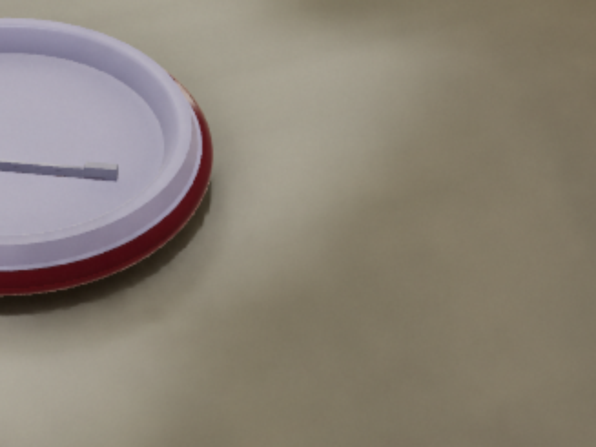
### For this image, is the surface at (562, 247) less than 2 inches away from the camera? Write 1 for yes and 0 for no.
0

### I'd like to know how much farther the surface at (547, 39) is than the surface at (10, 219) from where the camera is. Report lengths in inches.
2 inches.

### What is the distance between the camera and the surface at (303, 345) in inches?
5 inches.

### what is distance between the surface at (595, 39) and the surface at (562, 247)
Report lengths in inches.
2 inches.

### Tell me: the surface at (595, 39) or the surface at (205, 165), which is nearer the camera?
The surface at (205, 165).

### camera to the surface at (400, 263) distance pls
Report lengths in inches.
6 inches.

### Give the 3D distance separating the surface at (400, 263) and the surface at (547, 39). Report lengths in inches.
2 inches.

